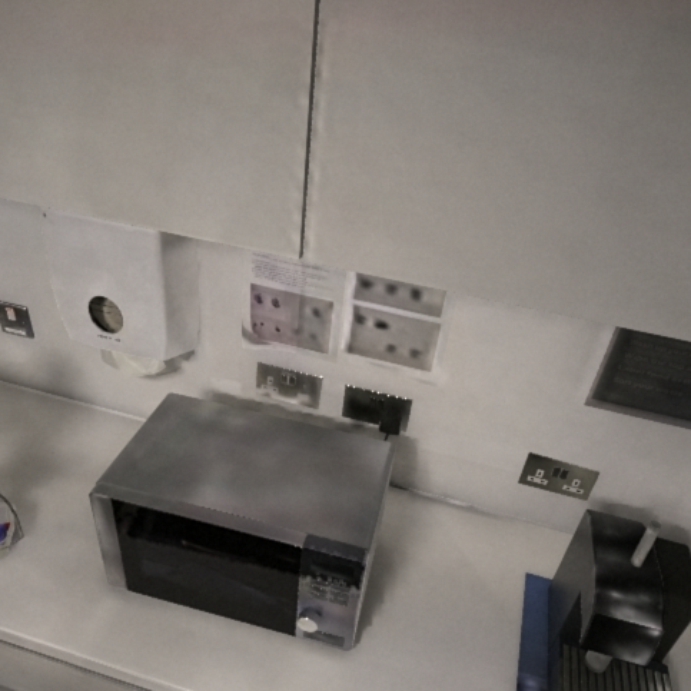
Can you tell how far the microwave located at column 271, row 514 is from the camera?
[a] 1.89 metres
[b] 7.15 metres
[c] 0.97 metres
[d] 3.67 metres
c
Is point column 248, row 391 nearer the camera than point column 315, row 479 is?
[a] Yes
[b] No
b
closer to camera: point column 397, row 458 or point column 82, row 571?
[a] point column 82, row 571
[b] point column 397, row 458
a
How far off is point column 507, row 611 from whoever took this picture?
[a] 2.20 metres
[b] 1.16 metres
b
